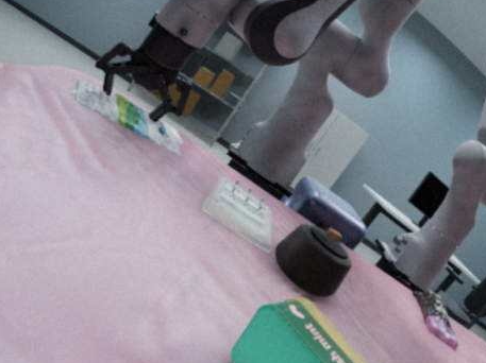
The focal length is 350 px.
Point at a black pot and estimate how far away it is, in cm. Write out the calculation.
Position in the image: (311, 271)
Edge pixels: (294, 283), (324, 247)
Size in pixels = √((324 − 294)² + (283 − 247)²) = 47 px
Physical size ≈ 5.5 cm
Depth = focal length × physical size / size in pixels = 350 × 5.5 / 47 = 41.0 cm
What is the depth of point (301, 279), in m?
0.385
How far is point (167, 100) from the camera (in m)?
0.555
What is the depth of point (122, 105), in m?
0.533
